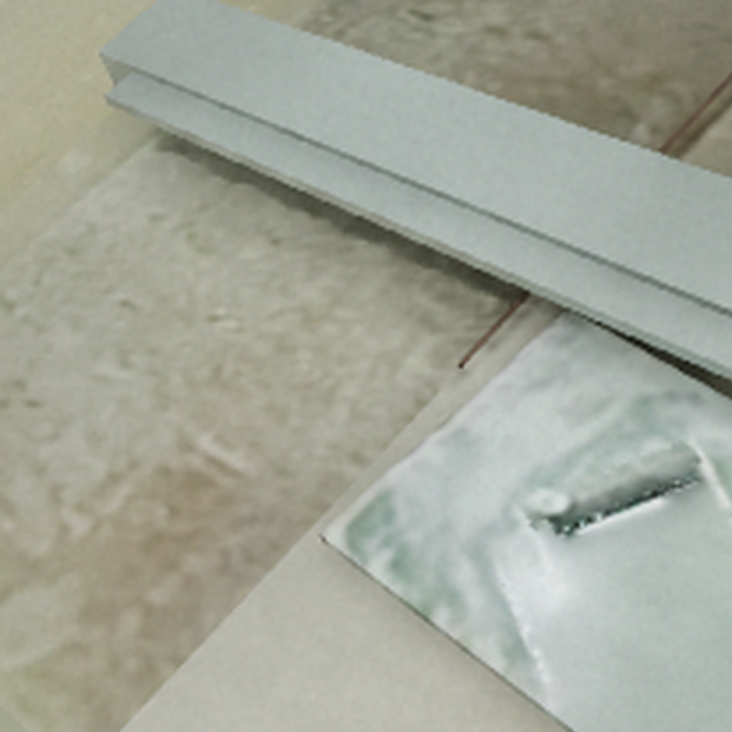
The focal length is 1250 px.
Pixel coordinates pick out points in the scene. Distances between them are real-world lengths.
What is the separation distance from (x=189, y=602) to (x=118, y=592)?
0.73 inches

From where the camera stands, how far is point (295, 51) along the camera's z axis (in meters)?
0.343

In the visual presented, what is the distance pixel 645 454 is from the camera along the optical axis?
0.249 meters

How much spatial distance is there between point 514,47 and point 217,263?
10.6 cm

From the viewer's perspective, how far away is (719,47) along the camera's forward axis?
0.352 meters

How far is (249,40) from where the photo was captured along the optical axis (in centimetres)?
35.1

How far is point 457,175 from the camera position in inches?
11.62

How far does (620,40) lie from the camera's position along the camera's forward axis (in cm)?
36.4

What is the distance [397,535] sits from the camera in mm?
251

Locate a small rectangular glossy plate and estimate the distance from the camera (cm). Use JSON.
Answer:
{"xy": [716, 638], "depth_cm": 21.9}

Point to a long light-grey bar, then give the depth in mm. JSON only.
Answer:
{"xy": [231, 83], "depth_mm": 341}

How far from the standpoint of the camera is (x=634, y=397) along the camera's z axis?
259 millimetres

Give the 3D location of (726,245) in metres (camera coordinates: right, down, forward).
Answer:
(0.073, -0.023, 0.260)

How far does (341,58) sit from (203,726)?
17.9 cm

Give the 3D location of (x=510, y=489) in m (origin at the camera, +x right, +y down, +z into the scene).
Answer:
(0.029, 0.025, 0.252)
